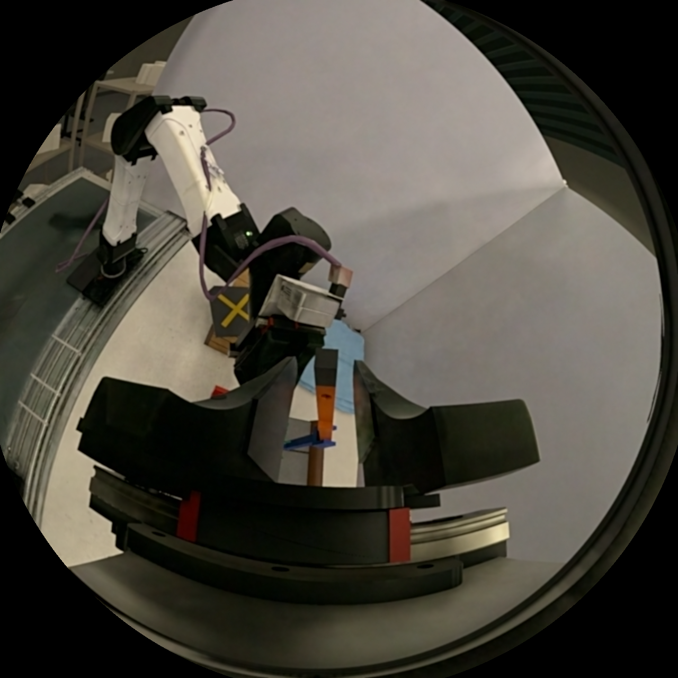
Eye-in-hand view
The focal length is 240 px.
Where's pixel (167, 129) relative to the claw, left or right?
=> Left for pixel (167, 129).
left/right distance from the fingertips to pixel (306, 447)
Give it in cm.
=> About 4.9 centimeters left, I think.
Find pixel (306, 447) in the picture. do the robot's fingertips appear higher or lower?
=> In the picture, the robot's fingertips appear higher than pixel (306, 447).
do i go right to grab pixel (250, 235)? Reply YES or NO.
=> NO
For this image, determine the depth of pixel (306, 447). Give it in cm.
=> It's about 40.5 centimeters away.
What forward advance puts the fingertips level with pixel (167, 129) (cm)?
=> Pixel (167, 129): 20.8 centimeters.
